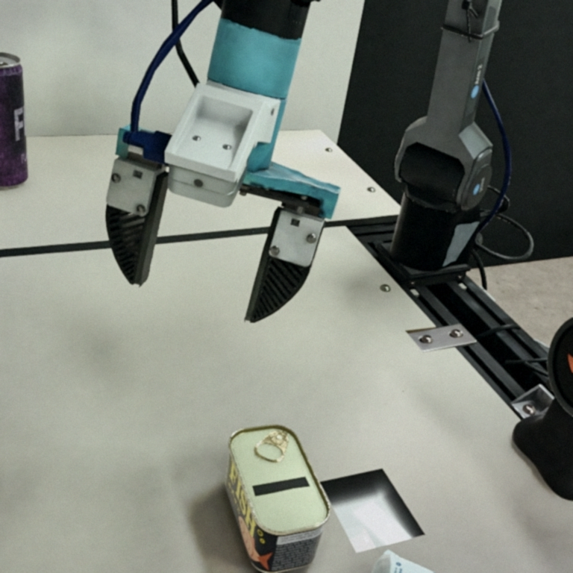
Point (263, 49) is at a depth of 47.8 centimeters.
As for point (270, 200) and the rectangular tin can at (274, 535), the farther away is point (270, 200).
Of the two, point (239, 571) and point (309, 336), the one nearest the camera is point (239, 571).
The z-distance from the camera to point (371, 315) is 81.8 centimeters.
Point (260, 567) appears at a camera distance of 52.4 centimeters.
